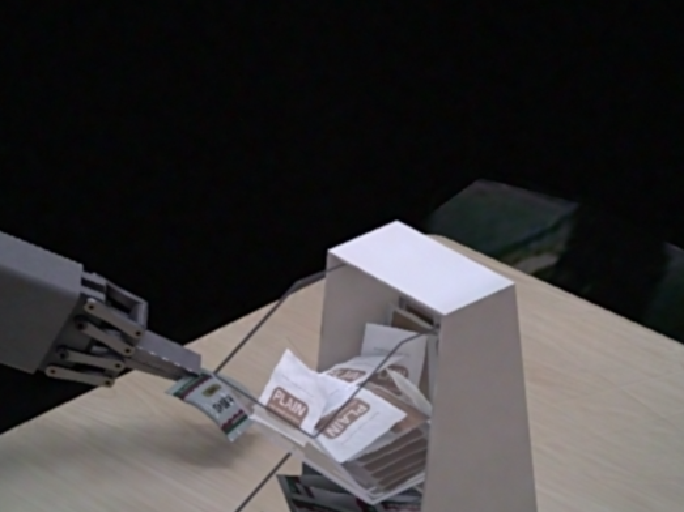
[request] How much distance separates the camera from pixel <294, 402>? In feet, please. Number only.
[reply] 8.2
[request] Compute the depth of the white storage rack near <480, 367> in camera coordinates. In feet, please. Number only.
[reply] 8.1
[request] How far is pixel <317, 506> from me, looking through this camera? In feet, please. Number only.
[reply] 8.3
